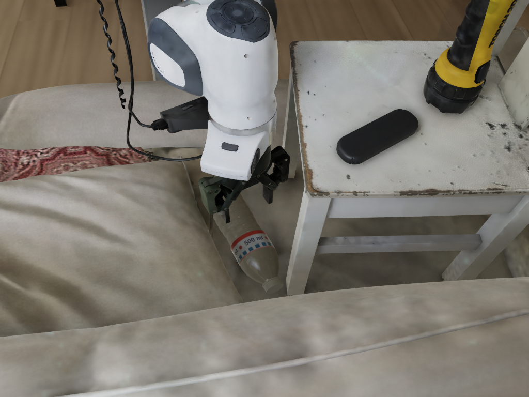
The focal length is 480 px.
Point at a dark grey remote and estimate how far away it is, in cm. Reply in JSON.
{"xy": [360, 140], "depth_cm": 55.5}
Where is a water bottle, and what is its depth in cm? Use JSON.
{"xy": [247, 252], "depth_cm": 74.2}
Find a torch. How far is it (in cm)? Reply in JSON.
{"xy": [454, 94], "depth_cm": 57.2}
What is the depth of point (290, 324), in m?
0.365
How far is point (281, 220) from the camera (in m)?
0.847
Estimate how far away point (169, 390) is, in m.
0.310
